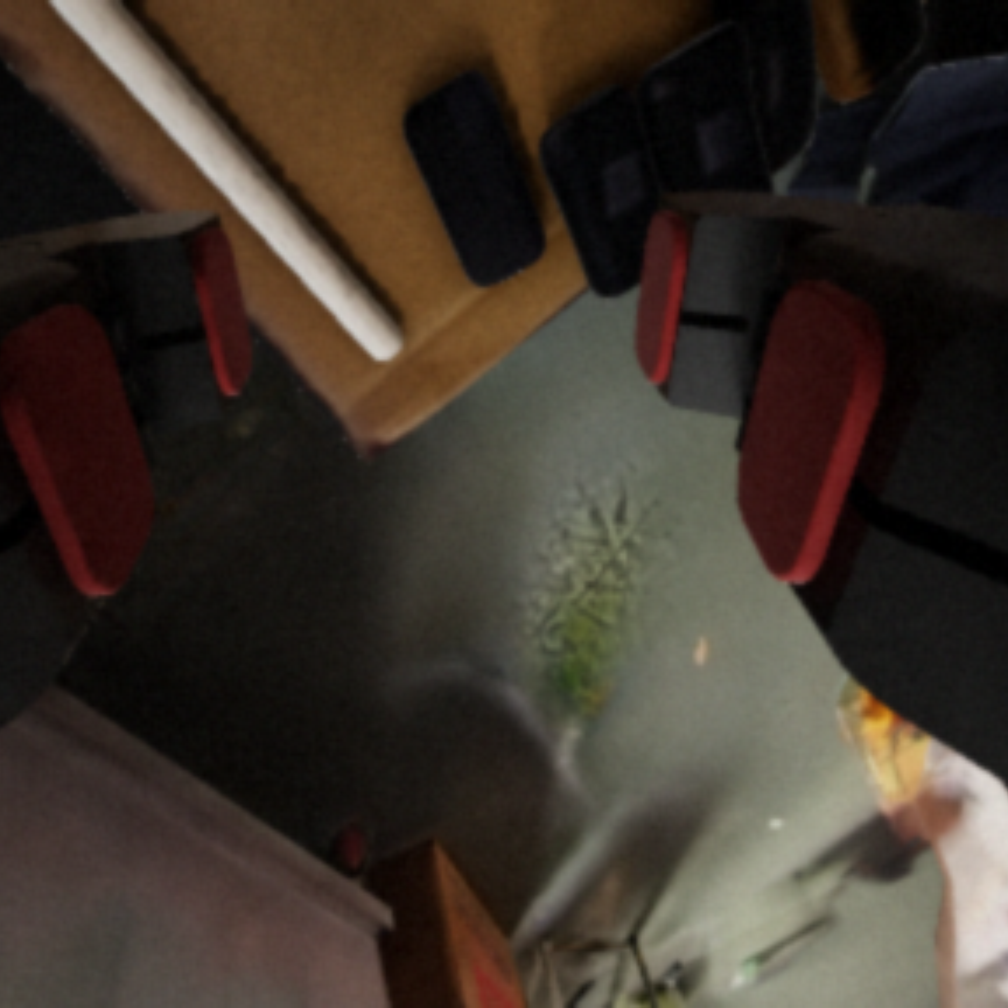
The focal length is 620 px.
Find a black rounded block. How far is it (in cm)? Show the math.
Position in the image: (610, 236)
Endpoints: (560, 211), (657, 173)
Size in pixels = √((657 - 560)² + (211 - 173)²) = 104 px
True size ≈ 4.1 cm
Distance = focal length × true size / size in pixels = 620 × 4.1 / 104 = 24.4 cm
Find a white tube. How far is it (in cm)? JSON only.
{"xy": [145, 75], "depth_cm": 21.5}
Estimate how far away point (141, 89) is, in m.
0.218
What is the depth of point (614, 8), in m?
0.246
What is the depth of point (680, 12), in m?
0.251
